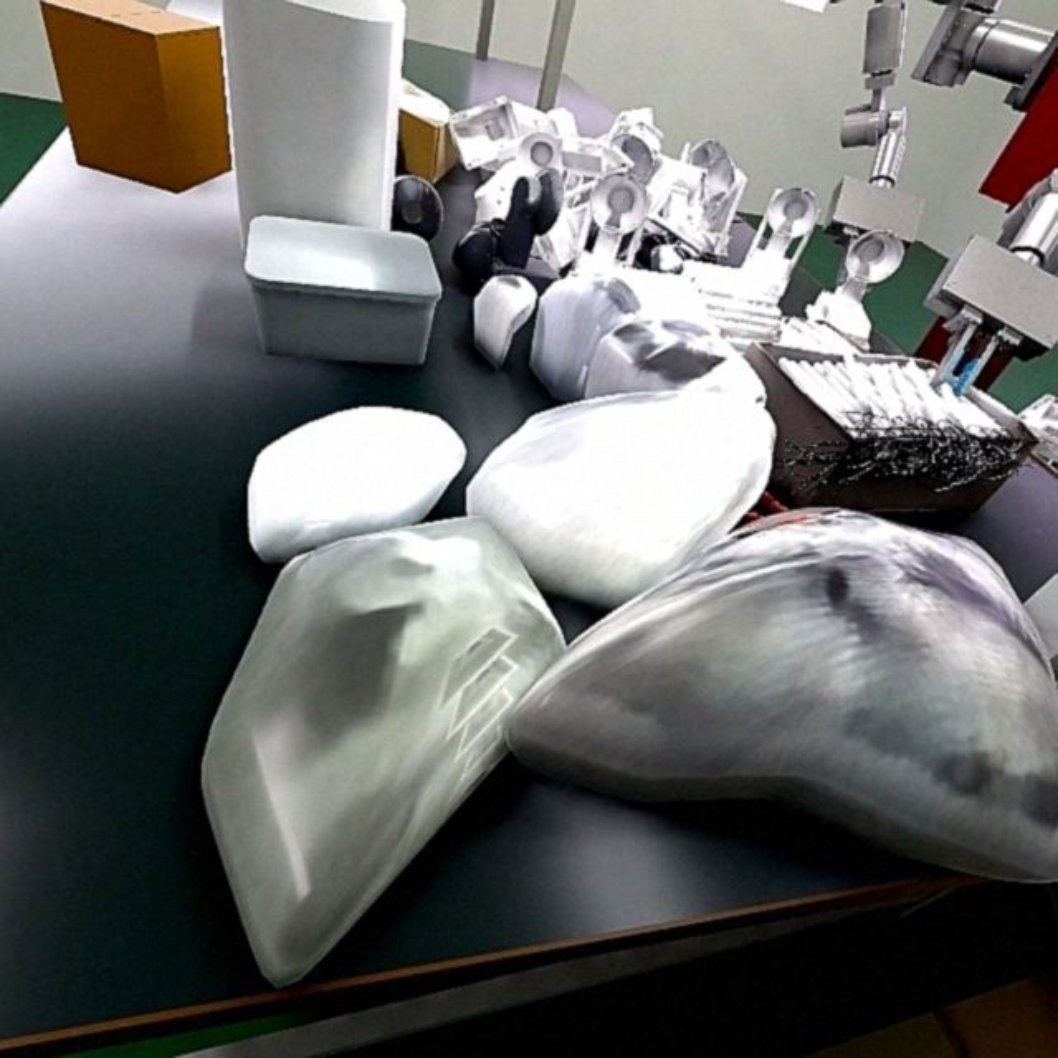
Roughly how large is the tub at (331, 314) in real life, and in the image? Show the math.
Physical size ≈ 19.6 cm
Edges: (251, 285), (441, 296)
Size in the image = √((441 − 251)² + (296 − 285)²) = 190 px
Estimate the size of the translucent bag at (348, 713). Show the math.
Physical size ≈ 27.5 cm
Edges: (221, 856), (504, 539)
Size in the image = √((504 − 221)² + (856 − 539)²) = 425 px
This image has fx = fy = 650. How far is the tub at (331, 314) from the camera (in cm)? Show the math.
Distance from the camera = focal length × physical size / size in the image = 650 × 19.6 / 190 = 67.1 cm
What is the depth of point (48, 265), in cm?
77.2
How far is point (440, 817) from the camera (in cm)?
37.3
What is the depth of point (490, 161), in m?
1.293
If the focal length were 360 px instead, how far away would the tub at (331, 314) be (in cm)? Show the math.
Distance from the camera = focal length × physical size / size in the image = 360 × 19.6 / 190 = 37.1 cm
